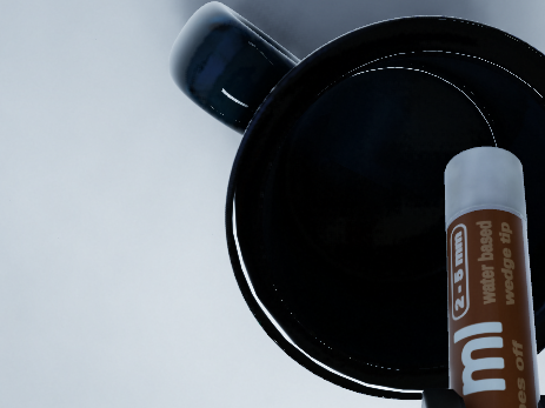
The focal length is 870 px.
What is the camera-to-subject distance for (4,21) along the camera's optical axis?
315 mm

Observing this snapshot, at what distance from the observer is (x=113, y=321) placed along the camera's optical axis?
333mm

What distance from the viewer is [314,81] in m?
0.223

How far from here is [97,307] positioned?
332 mm

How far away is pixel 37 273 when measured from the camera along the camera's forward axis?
331 mm

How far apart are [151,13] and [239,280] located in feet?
0.400

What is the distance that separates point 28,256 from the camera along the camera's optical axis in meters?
0.330

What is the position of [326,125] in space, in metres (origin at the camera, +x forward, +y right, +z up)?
(0.304, 0.019, 0.027)

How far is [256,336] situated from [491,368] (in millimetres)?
183

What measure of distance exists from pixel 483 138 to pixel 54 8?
156 millimetres

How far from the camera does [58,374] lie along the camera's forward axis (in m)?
0.338

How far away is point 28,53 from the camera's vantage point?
1.040 ft

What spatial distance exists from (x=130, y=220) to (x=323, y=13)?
0.103 meters

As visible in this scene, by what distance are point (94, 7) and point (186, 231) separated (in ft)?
0.276

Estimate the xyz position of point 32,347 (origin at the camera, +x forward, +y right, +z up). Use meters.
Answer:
(0.336, -0.092, -0.056)

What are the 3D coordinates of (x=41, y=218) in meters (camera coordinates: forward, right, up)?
(0.327, -0.085, -0.006)

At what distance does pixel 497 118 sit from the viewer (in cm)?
29.7
